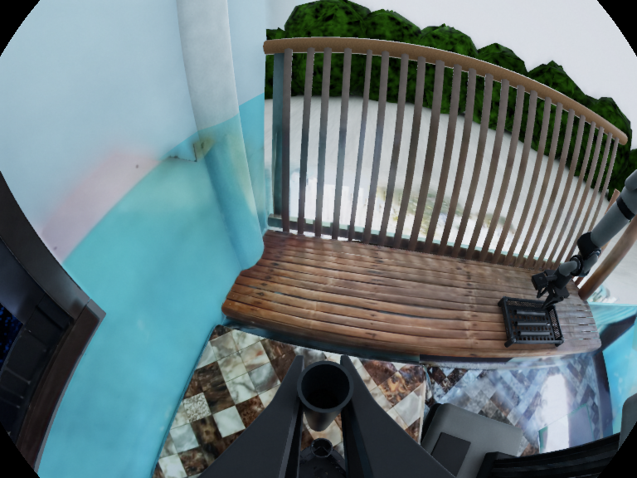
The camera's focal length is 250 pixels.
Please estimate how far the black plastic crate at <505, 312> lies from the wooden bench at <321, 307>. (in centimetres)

57.7 cm

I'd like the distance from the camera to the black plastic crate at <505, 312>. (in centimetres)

61.0 cm

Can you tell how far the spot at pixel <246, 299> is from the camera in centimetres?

71.5 cm

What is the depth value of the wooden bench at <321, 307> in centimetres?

69.8 cm

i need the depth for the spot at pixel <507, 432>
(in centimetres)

61.8 cm

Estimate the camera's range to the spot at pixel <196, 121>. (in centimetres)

44.7 cm

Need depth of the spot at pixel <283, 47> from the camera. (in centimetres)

61.2 cm

